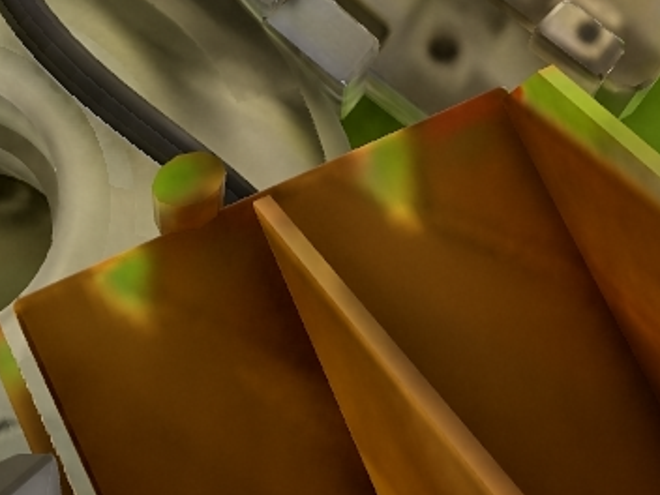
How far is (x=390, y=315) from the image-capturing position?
0.153 metres

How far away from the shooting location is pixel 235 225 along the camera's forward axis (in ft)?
0.504

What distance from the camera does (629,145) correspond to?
0.439 feet

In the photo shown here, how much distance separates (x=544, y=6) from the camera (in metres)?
0.244

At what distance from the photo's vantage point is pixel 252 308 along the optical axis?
15.2 cm

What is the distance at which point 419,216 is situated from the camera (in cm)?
15.5

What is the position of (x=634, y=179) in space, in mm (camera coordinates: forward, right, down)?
(135, 25, -6)

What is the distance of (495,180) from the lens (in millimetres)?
157

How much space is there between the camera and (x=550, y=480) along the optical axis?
0.494 ft

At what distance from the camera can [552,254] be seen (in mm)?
155
